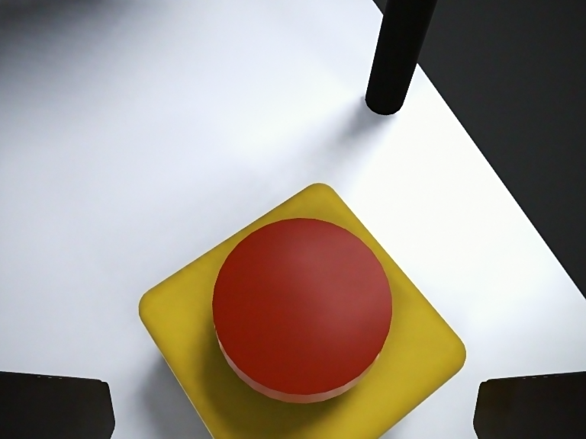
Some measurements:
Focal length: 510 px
Input: How far is the spot at <578, 104> away from the stop button box at <354, 321>? In inches, please. Just the number.
Output: 49.1
Input: Assess if the spot at <545, 167> is at a larger distance from the camera than the spot at <337, 347>. (Y/N)
Output: Y.
Input: How much more depth does the spot at <386, 265> have than the spot at <333, 260>? In inches, please. Just the number.
Output: 1.2
Input: Which one is less deep in the scene, the spot at <578, 104> or the stop button box at <354, 321>?
Output: stop button box at <354, 321>
Input: Let me know the depth of the spot at <269, 382>. In inches, please. Just the number.
Output: 4.2
